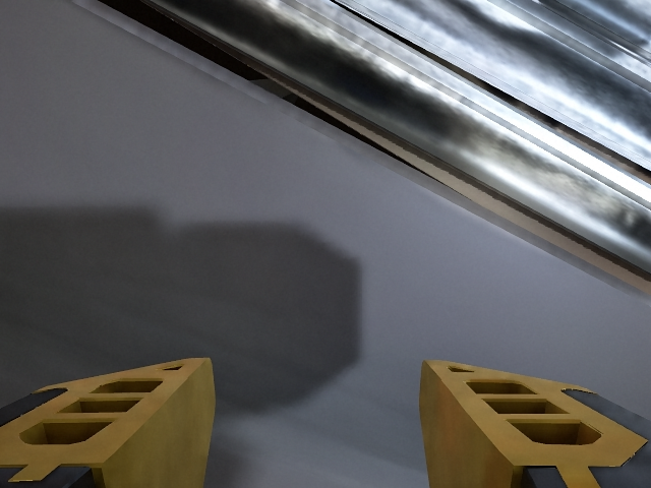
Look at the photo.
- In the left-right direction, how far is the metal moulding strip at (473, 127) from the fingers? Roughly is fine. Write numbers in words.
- right: five centimetres
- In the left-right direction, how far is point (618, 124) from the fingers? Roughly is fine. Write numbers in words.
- right: nine centimetres
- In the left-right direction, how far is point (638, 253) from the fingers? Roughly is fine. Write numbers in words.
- right: eleven centimetres
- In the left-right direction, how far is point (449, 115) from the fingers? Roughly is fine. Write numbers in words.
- right: four centimetres
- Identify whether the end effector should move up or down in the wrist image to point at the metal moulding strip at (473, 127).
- up
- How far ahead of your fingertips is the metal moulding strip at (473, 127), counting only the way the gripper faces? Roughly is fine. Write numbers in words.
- six centimetres
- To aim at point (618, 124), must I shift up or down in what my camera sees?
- up
